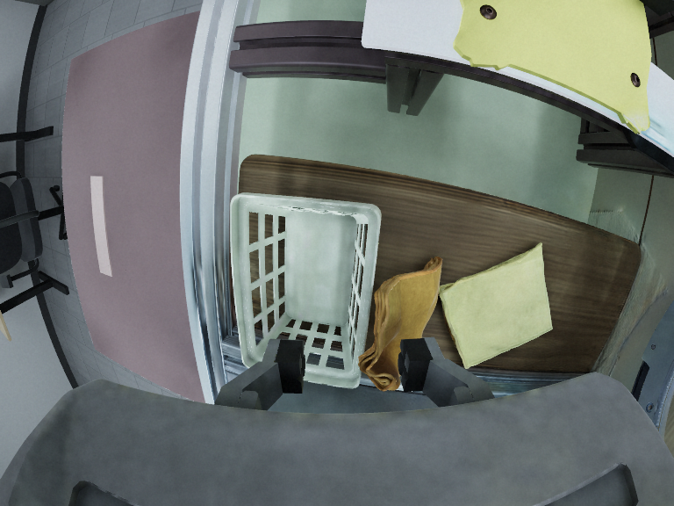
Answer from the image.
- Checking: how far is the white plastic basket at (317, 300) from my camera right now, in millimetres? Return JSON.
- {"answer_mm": 270}
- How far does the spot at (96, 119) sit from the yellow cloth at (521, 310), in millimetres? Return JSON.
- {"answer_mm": 749}
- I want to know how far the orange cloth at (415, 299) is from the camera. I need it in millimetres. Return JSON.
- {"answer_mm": 202}
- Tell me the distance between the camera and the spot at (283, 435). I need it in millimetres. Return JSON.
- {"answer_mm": 63}
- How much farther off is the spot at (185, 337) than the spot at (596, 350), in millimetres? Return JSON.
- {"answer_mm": 266}
